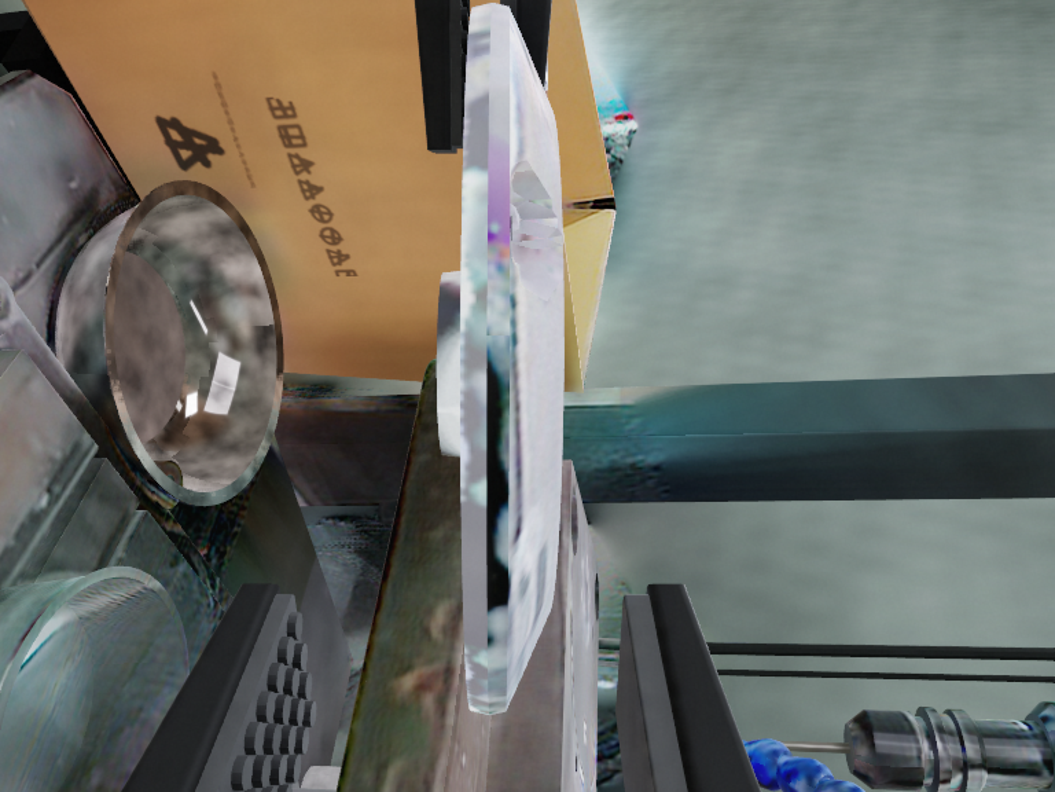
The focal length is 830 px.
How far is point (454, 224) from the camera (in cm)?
61.6
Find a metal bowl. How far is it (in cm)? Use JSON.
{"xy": [150, 277], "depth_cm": 61.1}
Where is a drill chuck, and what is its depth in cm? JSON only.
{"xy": [960, 740], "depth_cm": 31.4}
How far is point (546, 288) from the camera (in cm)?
12.4
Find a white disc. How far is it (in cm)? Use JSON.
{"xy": [503, 512], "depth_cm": 11.2}
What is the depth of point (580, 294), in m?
0.829
